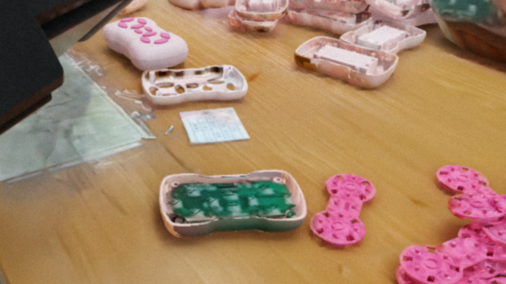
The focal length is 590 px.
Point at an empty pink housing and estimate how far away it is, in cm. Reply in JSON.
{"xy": [347, 55], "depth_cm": 55.2}
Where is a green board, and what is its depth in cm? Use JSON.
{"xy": [270, 201], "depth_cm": 36.2}
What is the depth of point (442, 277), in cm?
31.4
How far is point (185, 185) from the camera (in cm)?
37.5
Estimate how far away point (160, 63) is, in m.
0.543
